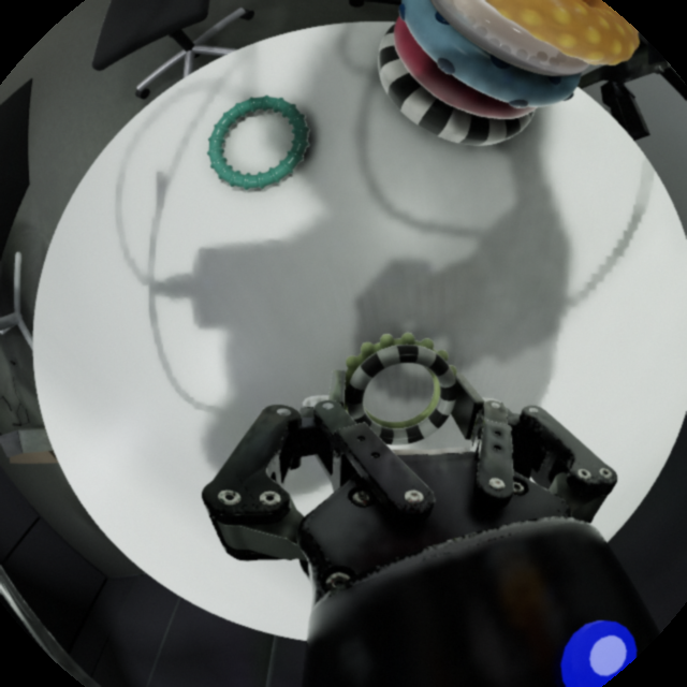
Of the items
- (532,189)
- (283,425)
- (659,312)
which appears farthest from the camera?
(659,312)

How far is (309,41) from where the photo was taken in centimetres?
12.0

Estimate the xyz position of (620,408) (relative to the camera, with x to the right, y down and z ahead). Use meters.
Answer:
(0.285, 0.067, 0.204)

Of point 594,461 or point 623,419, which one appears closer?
point 594,461

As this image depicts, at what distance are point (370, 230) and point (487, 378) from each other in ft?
0.42

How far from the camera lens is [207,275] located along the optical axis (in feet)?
0.56

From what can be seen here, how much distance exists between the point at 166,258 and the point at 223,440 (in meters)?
0.14

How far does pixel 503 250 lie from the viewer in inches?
6.47

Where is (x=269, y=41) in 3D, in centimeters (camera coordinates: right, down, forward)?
(-4.9, -20.2, 11.9)

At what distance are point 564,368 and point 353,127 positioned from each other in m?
0.23

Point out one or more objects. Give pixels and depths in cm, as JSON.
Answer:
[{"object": "striped ring", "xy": [389, 436], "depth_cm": 15.6}, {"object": "dark green ring", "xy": [216, 134], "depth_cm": 13.3}]

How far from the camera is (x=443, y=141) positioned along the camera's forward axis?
14.4 centimetres

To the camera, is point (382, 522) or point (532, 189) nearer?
point (382, 522)

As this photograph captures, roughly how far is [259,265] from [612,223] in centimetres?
26.9

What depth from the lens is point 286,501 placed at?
7.0 cm

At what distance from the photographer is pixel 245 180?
0.468 feet

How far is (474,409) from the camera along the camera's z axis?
0.420 feet

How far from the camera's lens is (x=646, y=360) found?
18.8 cm
